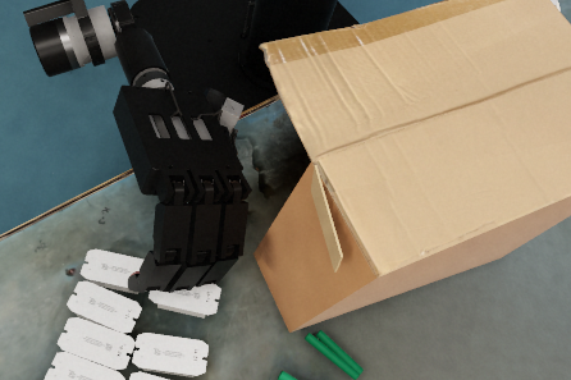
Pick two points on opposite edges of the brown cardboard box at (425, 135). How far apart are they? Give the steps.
Real size ≈ 27.9 cm
Edge pixels: (384, 18), (472, 267)
Size in pixels = √((472 − 384)² + (267 − 18)²) = 264 px
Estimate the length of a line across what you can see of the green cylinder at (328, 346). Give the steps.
Real size ≈ 7.4 cm
Edge pixels: (310, 332), (360, 373)
Size in pixels = √((360 − 310)² + (373 − 332)²) = 65 px
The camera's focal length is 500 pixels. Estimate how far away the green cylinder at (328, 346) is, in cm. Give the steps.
Distance from the camera = focal length × real size ÷ size in pixels = 500 × 7.4 ÷ 65 = 56.9 cm
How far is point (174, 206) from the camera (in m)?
0.477
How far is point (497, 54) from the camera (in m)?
0.491
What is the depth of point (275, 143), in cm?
74.8
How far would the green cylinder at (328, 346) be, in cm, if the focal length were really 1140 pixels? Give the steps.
Distance from the camera = focal length × real size ÷ size in pixels = 1140 × 7.4 ÷ 65 = 129.8 cm
